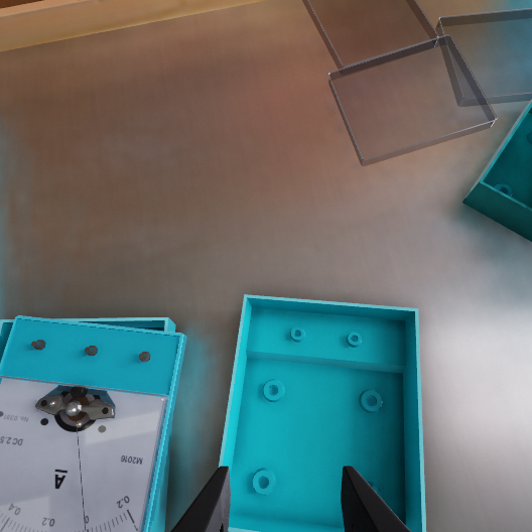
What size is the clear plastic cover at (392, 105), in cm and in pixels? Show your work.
Actual size: about 9.6 cm
Edge pixels: (343, 121), (476, 78)
Size in the image = sqrt((476 - 343)^2 + (121 - 78)^2) = 140 px
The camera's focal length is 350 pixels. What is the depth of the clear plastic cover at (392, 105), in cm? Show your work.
Distance = focal length * actual size / size in the image = 350 * 9.6 / 140 = 24.0 cm
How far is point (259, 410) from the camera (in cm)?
19.6
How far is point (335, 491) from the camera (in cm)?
18.0
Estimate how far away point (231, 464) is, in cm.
18.5
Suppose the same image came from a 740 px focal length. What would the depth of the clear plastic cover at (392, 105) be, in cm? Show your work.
Distance = focal length * actual size / size in the image = 740 * 9.6 / 140 = 50.7 cm
